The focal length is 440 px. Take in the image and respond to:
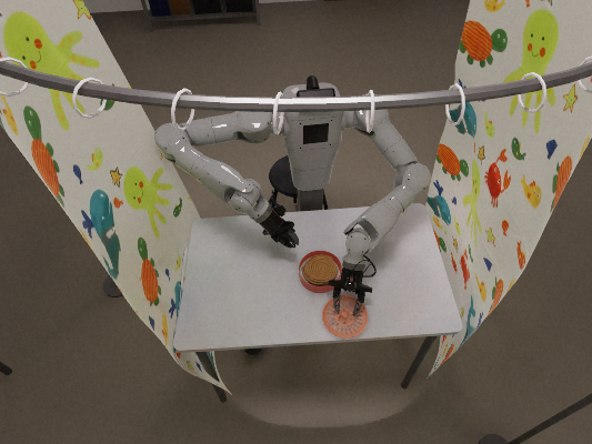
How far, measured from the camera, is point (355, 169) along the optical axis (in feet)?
9.888

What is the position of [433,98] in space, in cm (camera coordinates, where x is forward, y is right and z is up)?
(48.1, 15.3, 13.8)

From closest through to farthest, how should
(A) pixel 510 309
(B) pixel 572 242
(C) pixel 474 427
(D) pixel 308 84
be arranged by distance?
1. (D) pixel 308 84
2. (C) pixel 474 427
3. (A) pixel 510 309
4. (B) pixel 572 242

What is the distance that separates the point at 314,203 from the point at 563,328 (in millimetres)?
1537

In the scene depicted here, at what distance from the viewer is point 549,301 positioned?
2.368 m

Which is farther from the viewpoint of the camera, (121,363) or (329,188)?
(329,188)

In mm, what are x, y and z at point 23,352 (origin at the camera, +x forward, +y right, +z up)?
(2254, -1357, -652)

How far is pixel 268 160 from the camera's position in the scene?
121.16 inches

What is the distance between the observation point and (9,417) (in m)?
2.063

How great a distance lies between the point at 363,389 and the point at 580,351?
3.753 ft

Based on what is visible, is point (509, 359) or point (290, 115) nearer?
point (290, 115)

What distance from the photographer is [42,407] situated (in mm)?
2086

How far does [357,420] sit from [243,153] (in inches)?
74.72

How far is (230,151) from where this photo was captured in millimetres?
3137

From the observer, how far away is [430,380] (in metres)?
2.120

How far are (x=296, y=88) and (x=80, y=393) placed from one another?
5.710ft

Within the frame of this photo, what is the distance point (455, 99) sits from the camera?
485 millimetres
